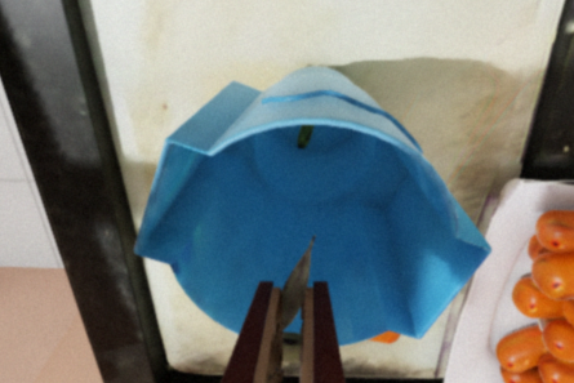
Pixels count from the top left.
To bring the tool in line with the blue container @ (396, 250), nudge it right.
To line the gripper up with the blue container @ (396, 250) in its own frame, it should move 0.042 metres right and 0.013 metres down.
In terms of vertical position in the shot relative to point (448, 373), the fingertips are further up.
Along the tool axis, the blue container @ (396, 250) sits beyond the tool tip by 0.073 metres.
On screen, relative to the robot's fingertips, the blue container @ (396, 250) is higher.
